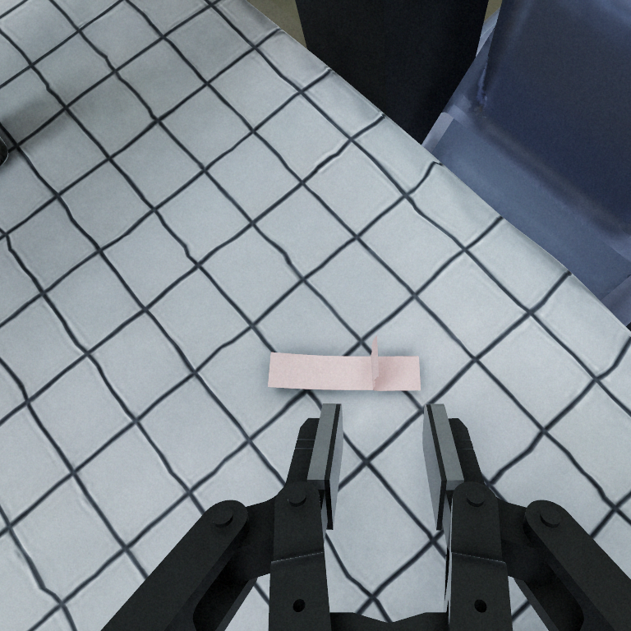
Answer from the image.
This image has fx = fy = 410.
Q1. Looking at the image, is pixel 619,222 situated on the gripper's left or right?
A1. right

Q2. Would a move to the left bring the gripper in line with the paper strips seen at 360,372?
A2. yes

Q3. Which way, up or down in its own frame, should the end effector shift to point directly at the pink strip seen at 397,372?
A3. down

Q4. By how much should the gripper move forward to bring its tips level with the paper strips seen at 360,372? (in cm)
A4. 5.9 centimeters

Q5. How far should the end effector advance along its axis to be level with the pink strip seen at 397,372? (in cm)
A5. 5.8 centimeters

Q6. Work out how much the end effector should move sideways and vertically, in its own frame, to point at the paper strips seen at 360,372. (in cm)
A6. left: 1.1 centimeters, then down: 1.4 centimeters

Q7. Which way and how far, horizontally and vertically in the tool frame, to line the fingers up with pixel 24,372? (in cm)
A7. left: 19.3 centimeters, then down: 2.2 centimeters

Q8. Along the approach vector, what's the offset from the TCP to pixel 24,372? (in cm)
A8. 7.0 centimeters

